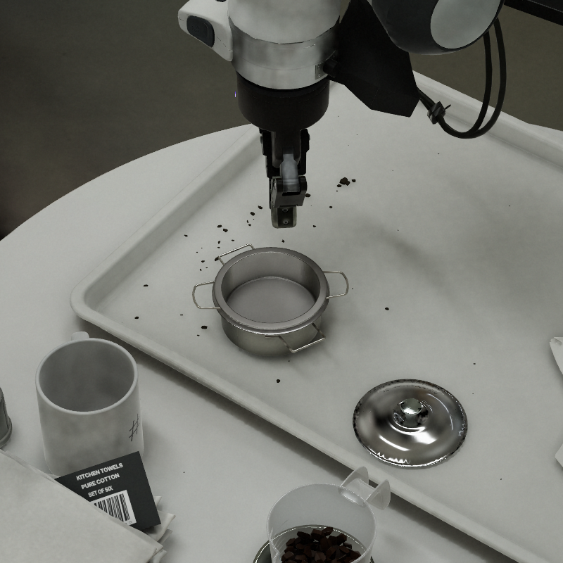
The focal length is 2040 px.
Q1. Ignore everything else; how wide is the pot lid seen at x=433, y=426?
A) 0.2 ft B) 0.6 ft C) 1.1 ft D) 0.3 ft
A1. D)

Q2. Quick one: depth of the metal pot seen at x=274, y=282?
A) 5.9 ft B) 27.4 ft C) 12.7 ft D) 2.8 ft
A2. A)

